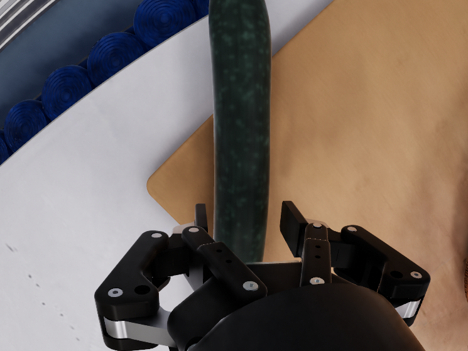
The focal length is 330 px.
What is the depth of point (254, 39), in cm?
18.4
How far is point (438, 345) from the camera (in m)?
0.258
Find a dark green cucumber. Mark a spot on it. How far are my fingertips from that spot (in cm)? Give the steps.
Where the fingertips would meet: at (242, 214), depth ≈ 21.3 cm
Dark green cucumber: at (244, 4), depth ≈ 17.9 cm
Forward = object depth − fingertip depth = 17.9 − 21.3 = -3.4 cm
Right of the fingertips ≈ -0.1 cm
Down from the fingertips ≈ -12.9 cm
Total distance = √(forward² + right² + down²) = √((-3.4)² + (-0.1)² + (-12.9)²) = 13.3 cm
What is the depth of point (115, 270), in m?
0.128
